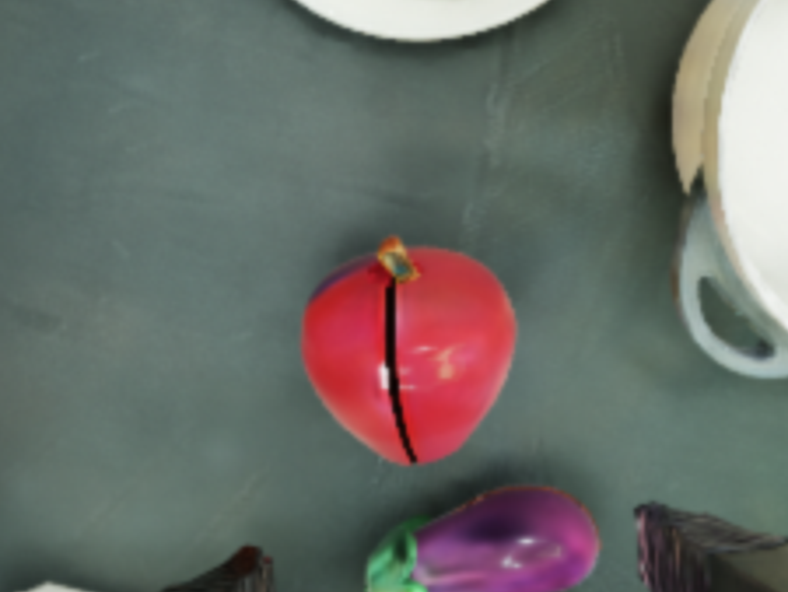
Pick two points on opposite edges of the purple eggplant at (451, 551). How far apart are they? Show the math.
True span ≈ 6.9 cm
Edges: (368, 565), (598, 528)
Apparent span = sqrt((598 - 368)^2 + (565 - 528)^2) = 233 px
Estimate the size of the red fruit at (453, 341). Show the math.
True span ≈ 4.8 cm
Edges: (442, 249), (465, 441)
Apparent span = sqrt((465 - 442)^2 + (441 - 249)^2) = 193 px
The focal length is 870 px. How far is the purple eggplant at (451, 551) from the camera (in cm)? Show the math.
Distance from the camera = focal length * true span / apparent span = 870 * 6.9 / 233 = 25.8 cm
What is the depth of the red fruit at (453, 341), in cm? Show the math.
Distance from the camera = focal length * true span / apparent span = 870 * 4.8 / 193 = 21.6 cm
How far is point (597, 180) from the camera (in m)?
0.23
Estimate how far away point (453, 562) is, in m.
0.25
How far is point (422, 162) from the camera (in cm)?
22.5
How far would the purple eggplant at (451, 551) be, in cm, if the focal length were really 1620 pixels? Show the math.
Distance from the camera = focal length * true span / apparent span = 1620 * 6.9 / 233 = 48.0 cm
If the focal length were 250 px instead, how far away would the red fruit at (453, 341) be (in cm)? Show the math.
Distance from the camera = focal length * true span / apparent span = 250 * 4.8 / 193 = 6.2 cm
